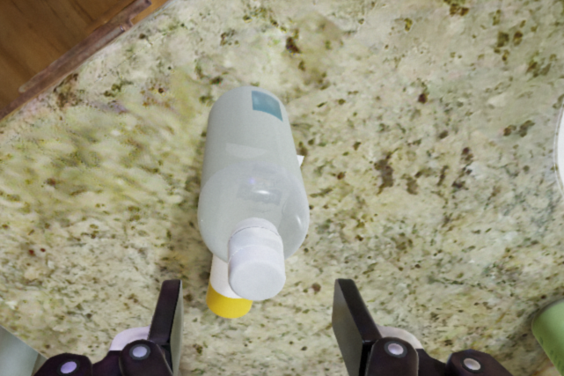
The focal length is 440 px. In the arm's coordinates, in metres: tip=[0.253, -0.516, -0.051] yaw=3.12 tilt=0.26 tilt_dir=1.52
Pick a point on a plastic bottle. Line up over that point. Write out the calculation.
Plastic bottle: pixel (244, 120)
Spot straight below the gripper: (254, 266)
Gap right in the picture ≈ -0.003 m
Gap up in the picture ≈ 0.020 m
Picture right, in the arm's axes = (cos(yaw), sin(yaw)) = (cos(3.12), sin(3.12)) = (-1.000, 0.022)
Picture up, in the arm's axes = (-sin(yaw), cos(yaw)) = (-0.022, -1.000)
Move = gap right × picture right + gap up × picture up = -0.003 × (-1.000, 0.022) + 0.020 × (-0.022, -1.000) = (0.003, -0.020) m
Target = tip + move = (0.253, -0.516) + (0.003, -0.020) = (0.256, -0.536) m
Distance to move = √(0.003² + (-0.020)²) = 0.02022 m
Lined up before moving (within 0.02 m)? 0.02022 ≥ 0.02, so no
